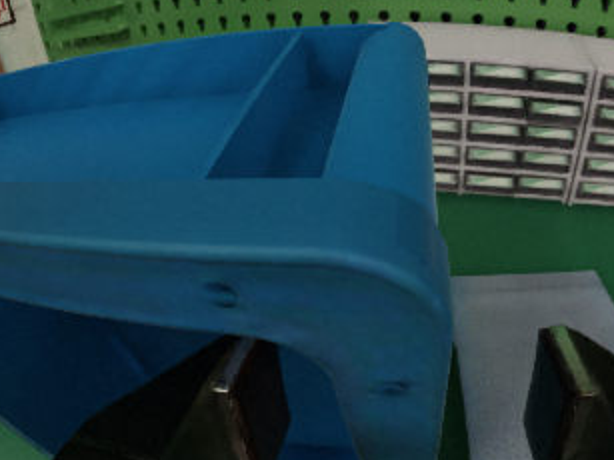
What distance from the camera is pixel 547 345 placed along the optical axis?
7.0cm

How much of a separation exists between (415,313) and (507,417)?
0.34 meters

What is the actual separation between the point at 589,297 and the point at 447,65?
13.20 inches

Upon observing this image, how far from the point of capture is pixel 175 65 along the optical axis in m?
0.14

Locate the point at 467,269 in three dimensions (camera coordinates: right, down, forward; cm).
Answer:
(20.0, 5.2, 53.2)

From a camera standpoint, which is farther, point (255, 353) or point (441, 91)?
point (441, 91)

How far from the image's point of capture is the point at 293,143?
0.11m

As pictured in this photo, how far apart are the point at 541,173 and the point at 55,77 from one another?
1.953 feet

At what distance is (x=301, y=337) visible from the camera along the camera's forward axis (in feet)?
0.22

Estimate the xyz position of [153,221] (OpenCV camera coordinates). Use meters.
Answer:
(-0.022, -0.001, 0.062)

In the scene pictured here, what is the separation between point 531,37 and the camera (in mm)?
529

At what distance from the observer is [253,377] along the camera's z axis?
77mm

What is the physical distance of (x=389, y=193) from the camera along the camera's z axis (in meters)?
0.06

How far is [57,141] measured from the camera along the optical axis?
140mm

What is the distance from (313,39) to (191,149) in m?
0.05

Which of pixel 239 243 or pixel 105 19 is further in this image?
pixel 105 19

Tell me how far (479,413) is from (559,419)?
315 mm

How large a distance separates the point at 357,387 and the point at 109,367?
0.27m

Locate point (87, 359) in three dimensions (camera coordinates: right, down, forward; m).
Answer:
(-0.150, 0.086, 0.267)

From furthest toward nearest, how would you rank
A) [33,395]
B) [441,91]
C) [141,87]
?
1. [441,91]
2. [33,395]
3. [141,87]

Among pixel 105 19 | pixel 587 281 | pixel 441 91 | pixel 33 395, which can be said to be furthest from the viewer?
pixel 105 19

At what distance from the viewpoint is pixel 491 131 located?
1.763ft

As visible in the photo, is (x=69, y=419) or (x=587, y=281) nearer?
(x=69, y=419)
